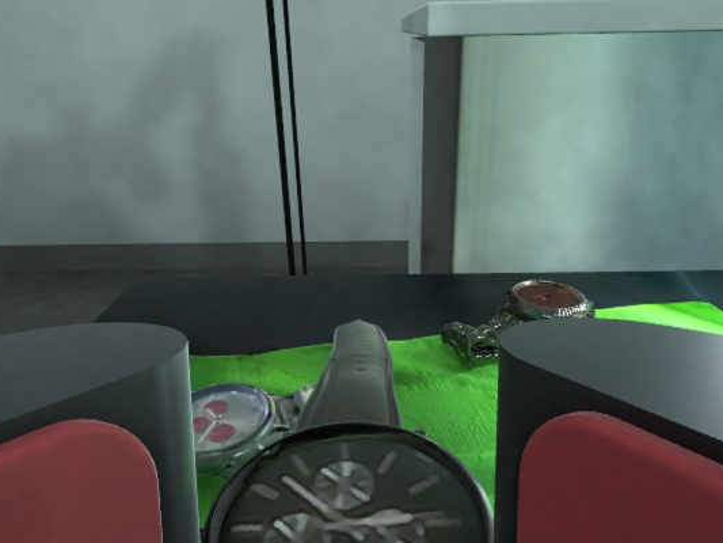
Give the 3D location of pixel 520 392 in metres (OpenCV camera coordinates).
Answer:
(0.016, 0.012, 0.055)

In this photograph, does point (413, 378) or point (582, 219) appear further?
point (582, 219)

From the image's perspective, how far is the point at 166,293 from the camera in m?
0.339

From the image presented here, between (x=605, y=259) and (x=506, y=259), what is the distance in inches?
2.87

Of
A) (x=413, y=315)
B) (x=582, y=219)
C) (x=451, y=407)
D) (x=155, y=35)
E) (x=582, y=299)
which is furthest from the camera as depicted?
(x=155, y=35)

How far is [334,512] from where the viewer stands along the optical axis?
0.080m

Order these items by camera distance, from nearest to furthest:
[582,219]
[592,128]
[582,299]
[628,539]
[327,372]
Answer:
[628,539] < [327,372] < [582,299] < [592,128] < [582,219]

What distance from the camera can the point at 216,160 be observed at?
1.895 metres

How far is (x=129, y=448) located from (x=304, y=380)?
202 millimetres

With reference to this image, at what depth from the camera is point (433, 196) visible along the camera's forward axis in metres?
0.390

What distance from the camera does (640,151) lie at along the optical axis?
0.372 metres

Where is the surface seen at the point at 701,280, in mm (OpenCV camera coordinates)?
(210, 5, 336)

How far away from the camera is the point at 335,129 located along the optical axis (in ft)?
6.030

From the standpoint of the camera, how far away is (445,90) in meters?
0.361

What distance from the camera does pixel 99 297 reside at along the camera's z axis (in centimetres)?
185.5

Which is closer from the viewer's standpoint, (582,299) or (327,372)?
(327,372)

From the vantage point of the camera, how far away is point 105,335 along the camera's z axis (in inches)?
2.58

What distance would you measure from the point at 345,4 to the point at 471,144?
1.505 meters

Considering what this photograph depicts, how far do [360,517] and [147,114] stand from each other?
1.978m

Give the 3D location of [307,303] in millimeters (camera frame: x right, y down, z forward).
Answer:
(-32, 19, 322)

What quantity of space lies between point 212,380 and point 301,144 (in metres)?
1.685

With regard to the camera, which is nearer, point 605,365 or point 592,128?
point 605,365

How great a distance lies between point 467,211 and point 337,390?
29.1 cm
